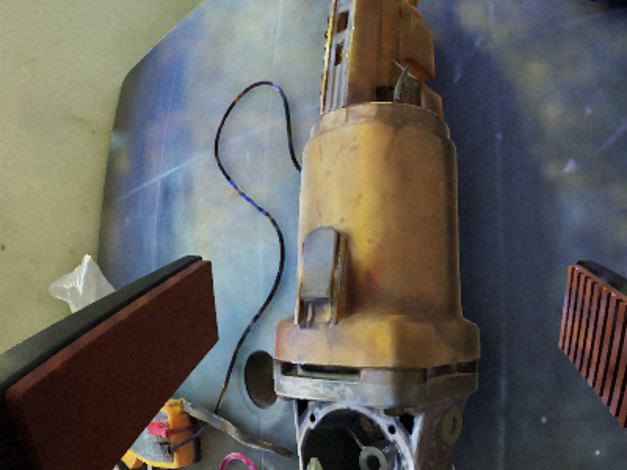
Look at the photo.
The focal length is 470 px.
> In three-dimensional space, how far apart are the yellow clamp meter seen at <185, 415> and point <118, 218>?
29.2 centimetres
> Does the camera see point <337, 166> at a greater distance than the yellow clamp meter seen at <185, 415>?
no
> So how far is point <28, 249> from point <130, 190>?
18.4 centimetres
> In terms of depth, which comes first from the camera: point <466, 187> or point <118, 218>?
point <466, 187>
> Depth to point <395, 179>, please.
17.6 centimetres
